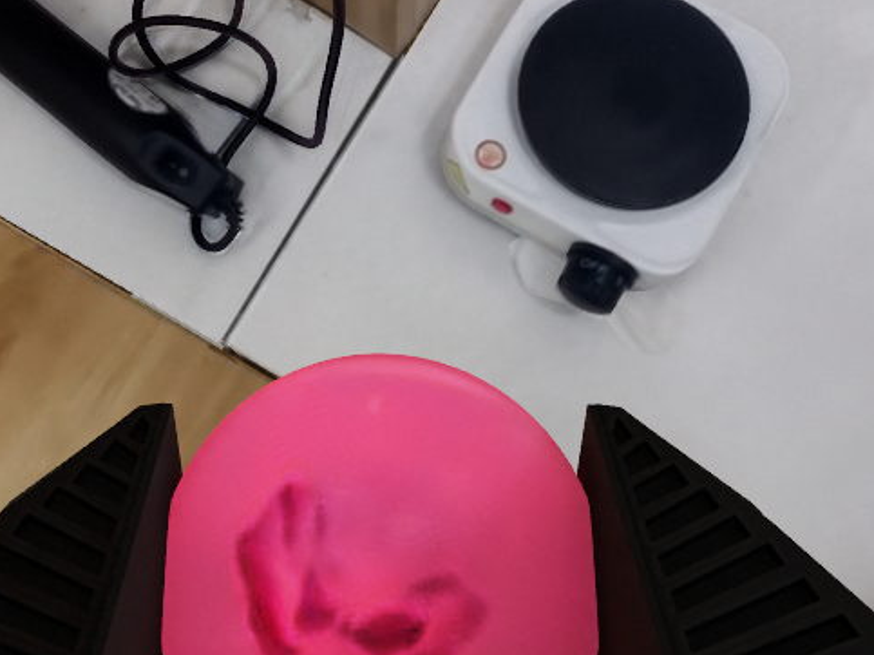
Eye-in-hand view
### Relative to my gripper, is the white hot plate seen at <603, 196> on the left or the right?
right

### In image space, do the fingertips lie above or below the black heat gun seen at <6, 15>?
below

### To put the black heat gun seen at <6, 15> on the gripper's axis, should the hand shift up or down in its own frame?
down

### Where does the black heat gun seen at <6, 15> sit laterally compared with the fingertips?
left: 18.1 cm

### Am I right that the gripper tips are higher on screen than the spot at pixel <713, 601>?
yes

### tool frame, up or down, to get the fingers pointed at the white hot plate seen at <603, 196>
down

